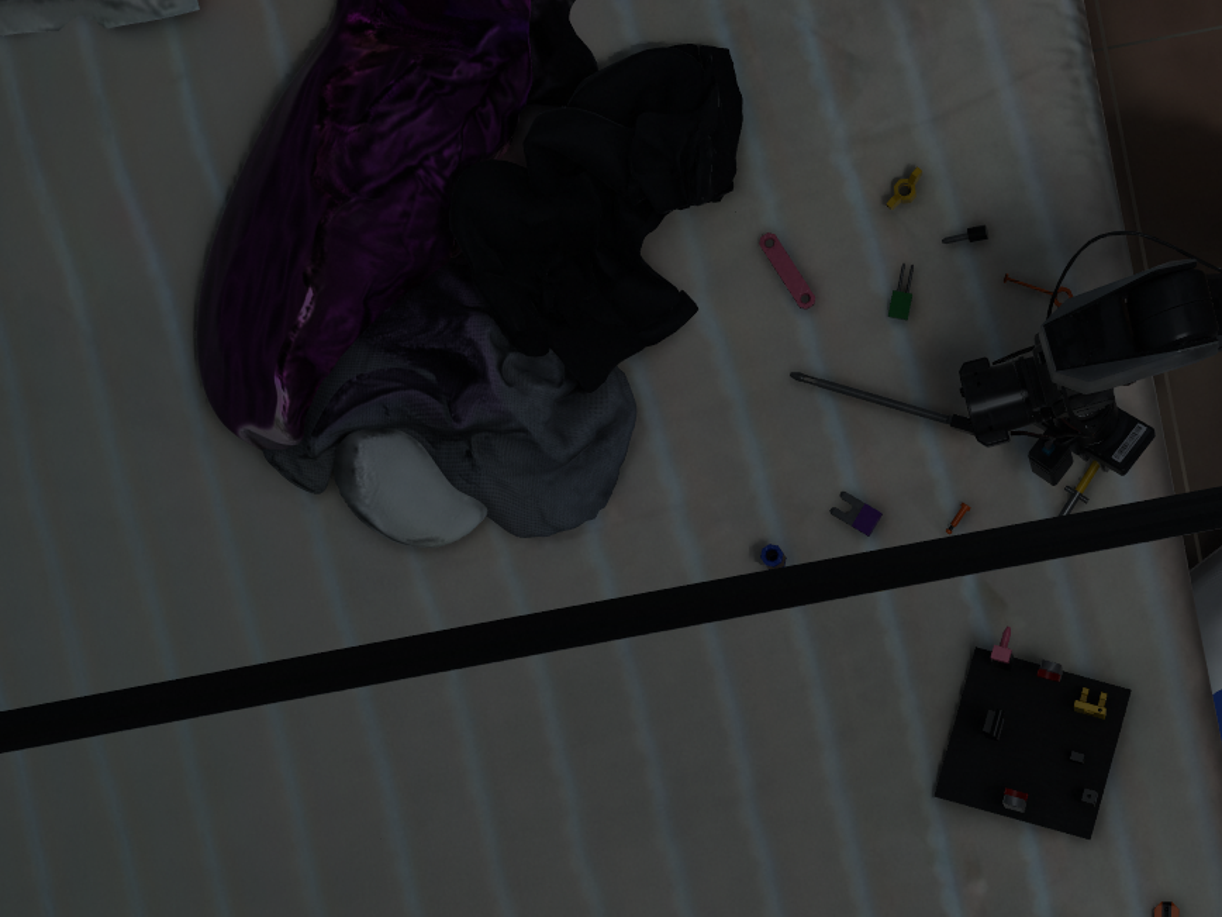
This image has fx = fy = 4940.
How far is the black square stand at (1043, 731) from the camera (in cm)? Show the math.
True size ≈ 14.4 cm
Endpoints: (958, 708), (1114, 751)
Size in the image = √((1114 − 958)² + (751 − 708)²) = 162 px
Depth = focal length × true size ÷ size in the image = 4940 × 14.4 ÷ 162 = 439.1 cm
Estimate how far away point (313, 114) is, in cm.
441.2
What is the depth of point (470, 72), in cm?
444.1
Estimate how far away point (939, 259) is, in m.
4.465
